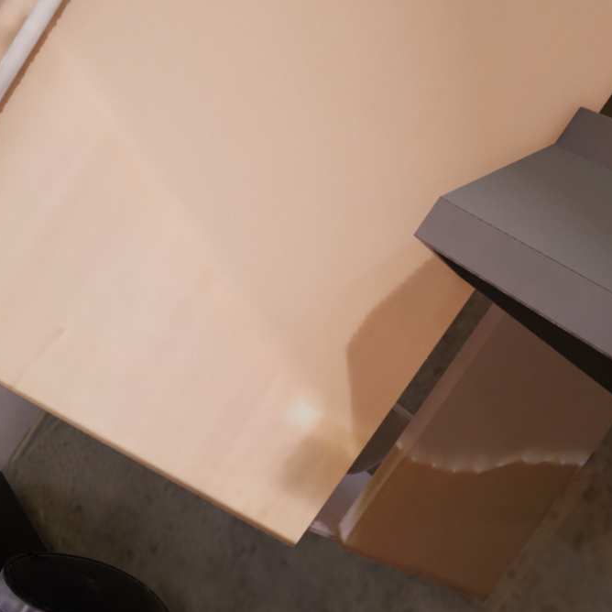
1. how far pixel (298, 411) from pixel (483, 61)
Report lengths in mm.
287
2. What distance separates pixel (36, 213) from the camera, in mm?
695
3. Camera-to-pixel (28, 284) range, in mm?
704
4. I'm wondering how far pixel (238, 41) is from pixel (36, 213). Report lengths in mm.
178
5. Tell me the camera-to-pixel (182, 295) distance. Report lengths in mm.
728
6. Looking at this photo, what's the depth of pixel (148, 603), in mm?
1182
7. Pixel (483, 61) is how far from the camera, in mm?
736
